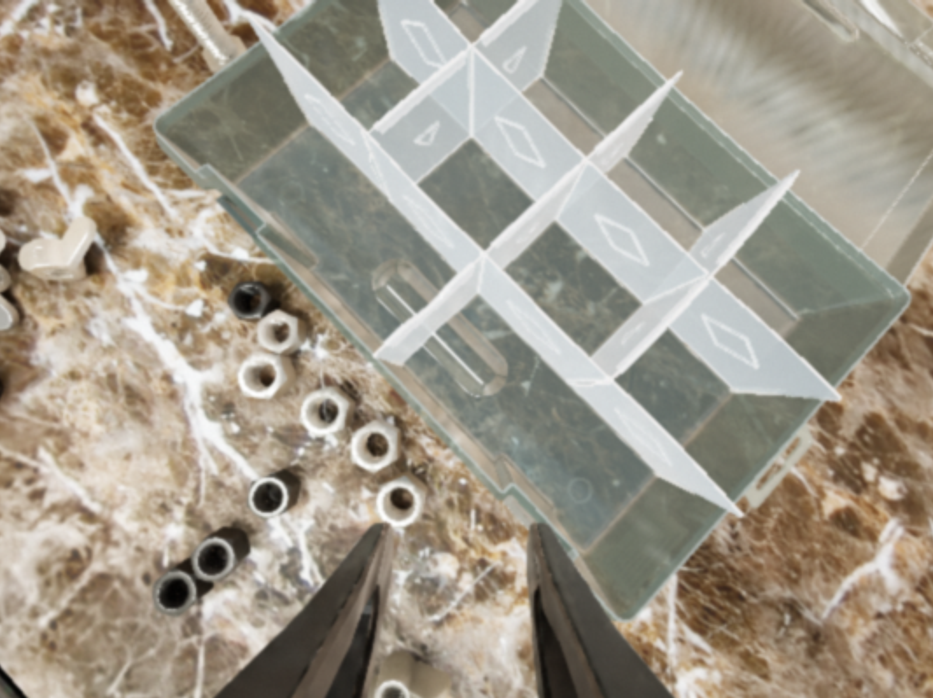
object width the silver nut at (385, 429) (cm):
3
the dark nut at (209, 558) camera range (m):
0.17
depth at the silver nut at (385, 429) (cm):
17
